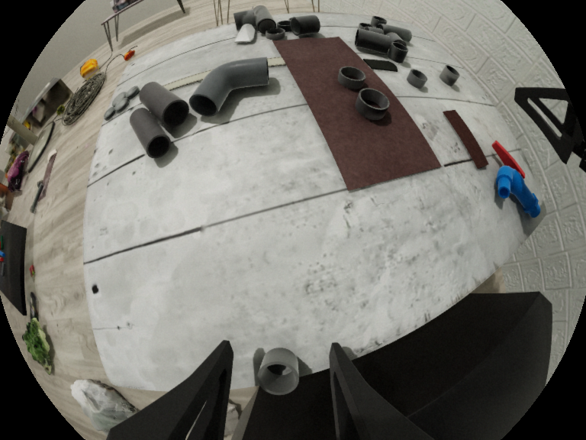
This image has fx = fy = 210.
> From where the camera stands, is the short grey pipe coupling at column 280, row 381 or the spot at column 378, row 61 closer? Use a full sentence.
Of the short grey pipe coupling at column 280, row 381 and the spot at column 378, row 61, the shallower in depth is the short grey pipe coupling at column 280, row 381.
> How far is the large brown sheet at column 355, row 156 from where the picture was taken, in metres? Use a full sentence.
Along the camera's viewing axis, the large brown sheet at column 355, row 156 is 0.152m out.
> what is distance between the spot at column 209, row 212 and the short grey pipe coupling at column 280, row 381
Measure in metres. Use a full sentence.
Taking depth into account, the spot at column 209, row 212 and the short grey pipe coupling at column 280, row 381 are 0.124m apart.
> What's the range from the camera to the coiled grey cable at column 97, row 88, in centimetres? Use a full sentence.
The coiled grey cable at column 97, row 88 lies at roughly 59.4cm from the camera.
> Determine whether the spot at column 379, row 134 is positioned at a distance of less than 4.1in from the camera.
no
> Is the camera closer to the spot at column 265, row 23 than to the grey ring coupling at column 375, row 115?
no
